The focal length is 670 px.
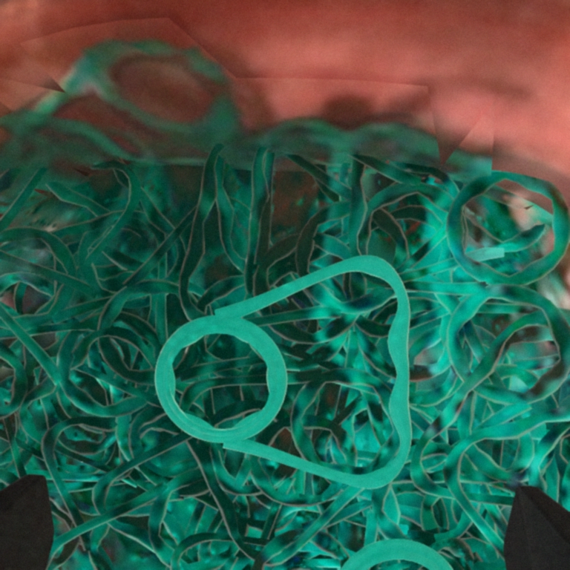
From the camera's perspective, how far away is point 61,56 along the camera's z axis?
0.162 metres

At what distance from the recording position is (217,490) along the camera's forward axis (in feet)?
0.659

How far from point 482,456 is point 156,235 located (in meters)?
0.120

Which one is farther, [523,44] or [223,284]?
[223,284]

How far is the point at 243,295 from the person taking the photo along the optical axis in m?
0.221

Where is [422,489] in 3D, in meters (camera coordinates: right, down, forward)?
(0.037, 0.055, 0.182)

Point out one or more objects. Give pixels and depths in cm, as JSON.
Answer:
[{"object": "green carry ring", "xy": [189, 331], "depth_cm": 16.4}]

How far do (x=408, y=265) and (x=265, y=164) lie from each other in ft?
0.163

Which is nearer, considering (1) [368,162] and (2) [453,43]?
(2) [453,43]

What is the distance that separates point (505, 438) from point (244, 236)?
100 mm

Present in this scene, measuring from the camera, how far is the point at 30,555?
0.105 m

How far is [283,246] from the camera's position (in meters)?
0.193

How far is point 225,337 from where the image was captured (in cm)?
22.3

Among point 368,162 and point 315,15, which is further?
point 368,162

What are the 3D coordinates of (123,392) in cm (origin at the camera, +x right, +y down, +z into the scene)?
(-5.1, 3.4, 21.4)

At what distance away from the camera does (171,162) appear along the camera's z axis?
22.0 cm

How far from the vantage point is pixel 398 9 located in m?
0.131

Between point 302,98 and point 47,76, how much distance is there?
6.7 cm
